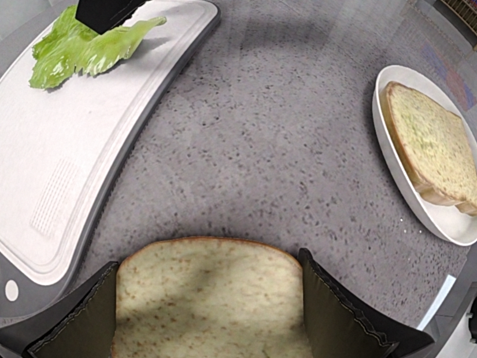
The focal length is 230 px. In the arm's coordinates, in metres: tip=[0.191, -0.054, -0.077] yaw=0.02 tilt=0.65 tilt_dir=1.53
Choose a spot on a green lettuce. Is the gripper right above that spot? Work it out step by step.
Green lettuce: pixel (58, 48)
Spot straight below the gripper: (211, 276)
Gap right in the image ≈ -0.152 m
Gap up in the image ≈ 0.184 m
Image right, in the arm's axes = (cos(yaw), sin(yaw)) = (cos(0.02), sin(0.02)) = (1.000, 0.020)
Image up, in the arm's axes = (-sin(yaw), cos(yaw)) = (-0.020, 1.000)
Move = gap right * image right + gap up * image up = -0.152 * (1.000, 0.020) + 0.184 * (-0.020, 1.000) = (-0.156, 0.181) m
New position = tip + move = (0.191, -0.054) + (-0.156, 0.181) = (0.035, 0.127) m
Distance to move = sqrt((-0.156)^2 + 0.181^2) = 0.239 m
Lined up (within 0.02 m)? 0.239 >= 0.02, so no
